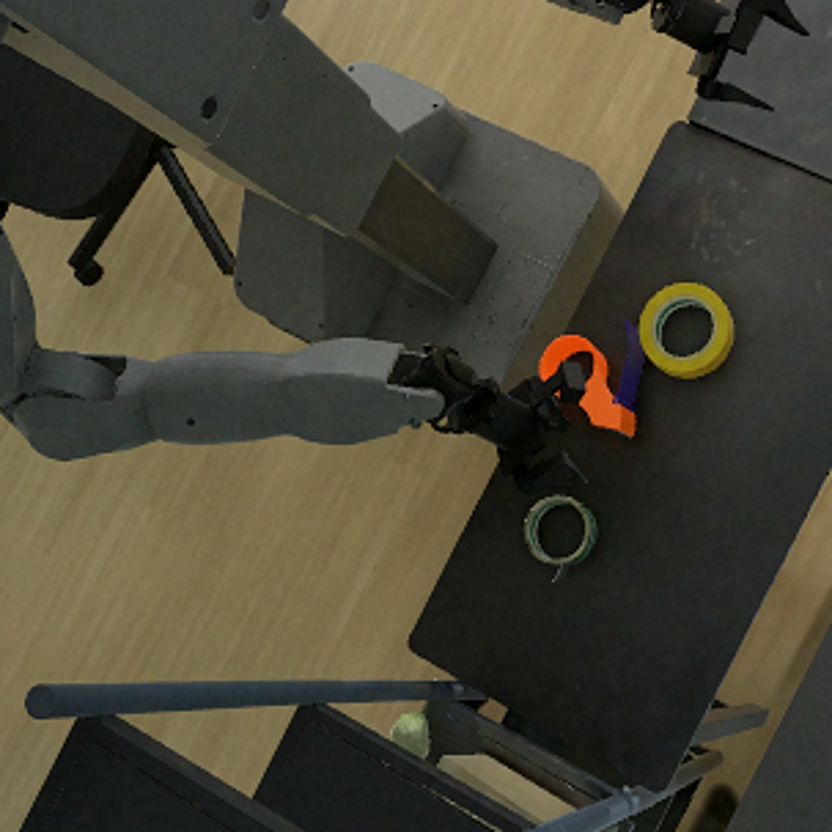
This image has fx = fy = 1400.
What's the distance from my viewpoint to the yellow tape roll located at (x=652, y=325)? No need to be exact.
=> about 1.8 m
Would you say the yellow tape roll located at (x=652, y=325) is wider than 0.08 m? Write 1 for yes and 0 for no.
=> 1
